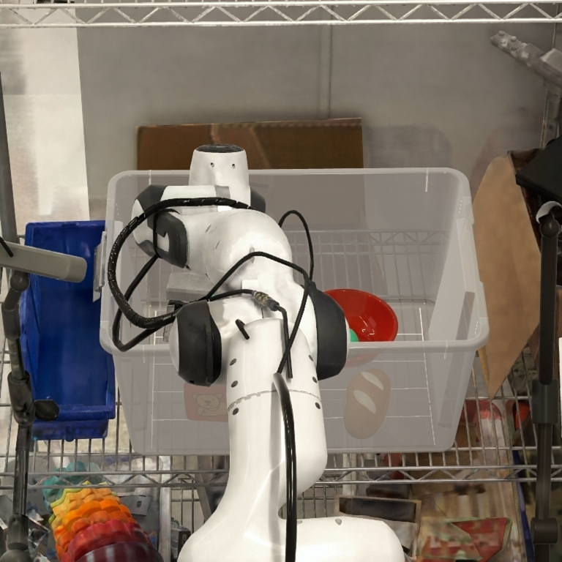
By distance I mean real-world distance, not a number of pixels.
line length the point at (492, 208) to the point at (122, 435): 1.12 m
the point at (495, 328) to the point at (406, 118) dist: 0.97 m
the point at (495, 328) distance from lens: 3.17 m
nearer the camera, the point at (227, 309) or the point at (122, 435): The point at (227, 309)
